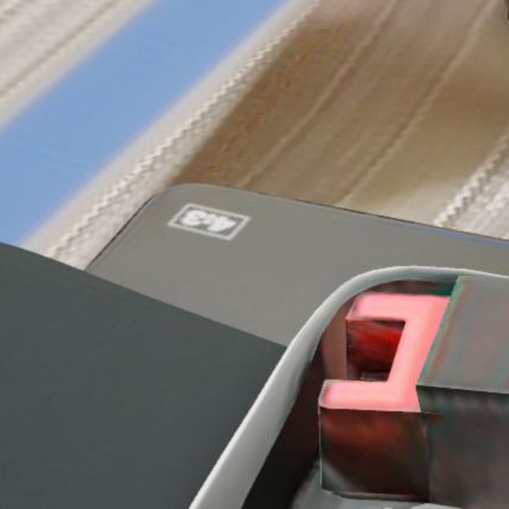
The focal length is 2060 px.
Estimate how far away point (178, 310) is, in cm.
39.1
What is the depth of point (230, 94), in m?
0.94
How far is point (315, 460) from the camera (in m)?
0.35
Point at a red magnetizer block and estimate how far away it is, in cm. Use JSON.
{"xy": [382, 339], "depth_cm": 35.0}
